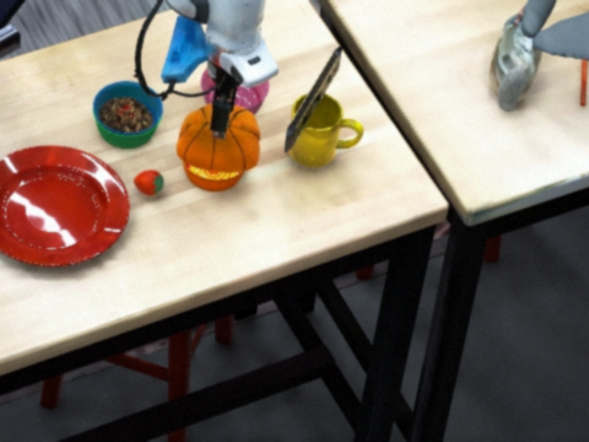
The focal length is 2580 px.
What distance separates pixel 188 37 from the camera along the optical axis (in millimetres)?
4148

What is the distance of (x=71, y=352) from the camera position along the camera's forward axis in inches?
164.86

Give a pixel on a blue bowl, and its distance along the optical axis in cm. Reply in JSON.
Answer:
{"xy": [102, 98], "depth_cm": 440.8}

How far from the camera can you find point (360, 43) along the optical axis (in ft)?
15.089

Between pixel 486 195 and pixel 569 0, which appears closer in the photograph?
pixel 486 195

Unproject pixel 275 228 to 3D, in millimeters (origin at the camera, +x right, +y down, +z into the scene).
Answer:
(-32, 13, 4310)

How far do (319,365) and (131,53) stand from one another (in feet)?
2.768

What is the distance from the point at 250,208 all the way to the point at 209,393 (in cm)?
74.3

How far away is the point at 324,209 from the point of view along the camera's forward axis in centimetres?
434.7

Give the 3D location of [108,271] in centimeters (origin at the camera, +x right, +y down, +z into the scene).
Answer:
(-30.5, 8.3, 421.9)

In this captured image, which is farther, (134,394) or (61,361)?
(134,394)

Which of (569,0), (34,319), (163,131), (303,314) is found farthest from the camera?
(303,314)

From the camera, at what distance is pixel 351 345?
16.828 ft

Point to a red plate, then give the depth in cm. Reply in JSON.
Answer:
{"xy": [76, 208], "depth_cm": 429.1}

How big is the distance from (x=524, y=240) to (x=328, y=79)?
4.283 ft

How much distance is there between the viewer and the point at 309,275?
171.46 inches

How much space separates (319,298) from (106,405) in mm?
528

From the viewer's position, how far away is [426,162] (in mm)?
4469

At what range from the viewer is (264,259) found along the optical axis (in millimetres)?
4266
